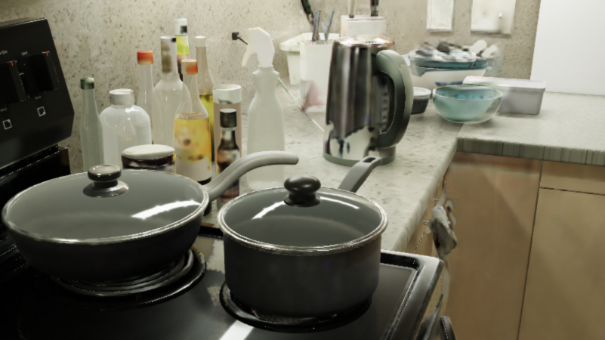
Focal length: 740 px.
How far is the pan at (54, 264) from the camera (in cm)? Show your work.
Real size ≈ 20.9 cm
Opposite edges: (23, 257), (194, 243)
Size in the image = √((194 − 23)² + (257 − 243)²) = 172 px
Depth = focal length × real size ÷ size in the image = 740 × 20.9 ÷ 172 = 89.9 cm
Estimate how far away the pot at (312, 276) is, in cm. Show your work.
Real size ≈ 17.5 cm
Opposite edges: (225, 274), (379, 276)
Size in the image = √((379 − 225)² + (276 − 274)²) = 154 px
Depth = focal length × real size ÷ size in the image = 740 × 17.5 ÷ 154 = 84.1 cm
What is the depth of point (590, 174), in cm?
163.8
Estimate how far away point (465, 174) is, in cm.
174.7
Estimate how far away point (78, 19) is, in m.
1.32
